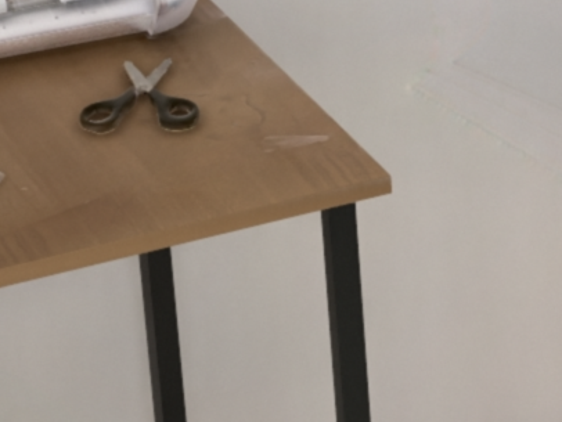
Prompt: depth from camera for the black handled scissors near [172, 123]
Response: 3.02 m

Prompt: I want to know how far the spot at [64, 150] is from the camera.
Response: 3.01 m

Prompt: Roughly how far is the spot at [159, 76] from the black handled scissors near [172, 123] in the actual scene?
Response: 0.09 m

Prompt: The spot at [154, 176] vs the spot at [161, 408]: is the first one nearer the camera?
Response: Yes

Prompt: Camera-to-spot at [236, 179] range?
Response: 2.95 m

Prompt: what is distance of the spot at [263, 60] to the camera
Response: 3.13 m

Prompt: Find the depth of the spot at [141, 107].
Response: 3.07 m

